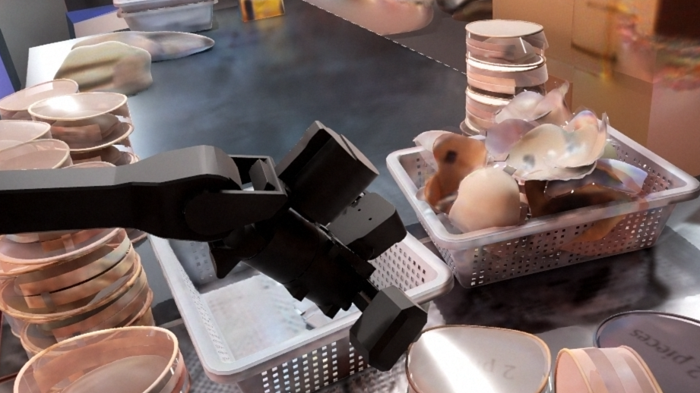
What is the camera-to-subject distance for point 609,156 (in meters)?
0.982

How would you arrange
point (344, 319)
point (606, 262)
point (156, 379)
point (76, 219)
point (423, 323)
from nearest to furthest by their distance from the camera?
point (76, 219) → point (423, 323) → point (156, 379) → point (344, 319) → point (606, 262)

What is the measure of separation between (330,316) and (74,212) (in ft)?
0.753

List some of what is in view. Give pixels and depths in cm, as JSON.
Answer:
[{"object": "oval case", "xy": [461, 372], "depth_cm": 71.7}, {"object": "round case", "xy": [36, 289], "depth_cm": 77.5}, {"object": "white basket", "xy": [451, 251], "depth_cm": 90.1}]

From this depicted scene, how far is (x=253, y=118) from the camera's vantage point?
5.550 feet

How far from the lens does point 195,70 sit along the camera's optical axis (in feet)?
7.107

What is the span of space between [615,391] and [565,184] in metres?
0.350

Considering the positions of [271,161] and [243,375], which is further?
[243,375]

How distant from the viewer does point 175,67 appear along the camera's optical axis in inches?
88.08

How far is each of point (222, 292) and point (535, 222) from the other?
1.598ft

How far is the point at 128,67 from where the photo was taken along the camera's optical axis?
1954 mm

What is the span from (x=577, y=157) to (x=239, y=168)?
541 mm

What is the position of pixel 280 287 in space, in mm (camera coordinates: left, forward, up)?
(108, 998, -142)

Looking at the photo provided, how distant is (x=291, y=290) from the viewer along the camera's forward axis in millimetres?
543

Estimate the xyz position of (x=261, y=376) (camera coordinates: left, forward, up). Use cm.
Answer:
(10.0, 72.4, -20.3)

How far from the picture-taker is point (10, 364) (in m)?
0.911

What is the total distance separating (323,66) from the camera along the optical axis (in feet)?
6.747

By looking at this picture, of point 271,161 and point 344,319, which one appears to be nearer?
point 271,161
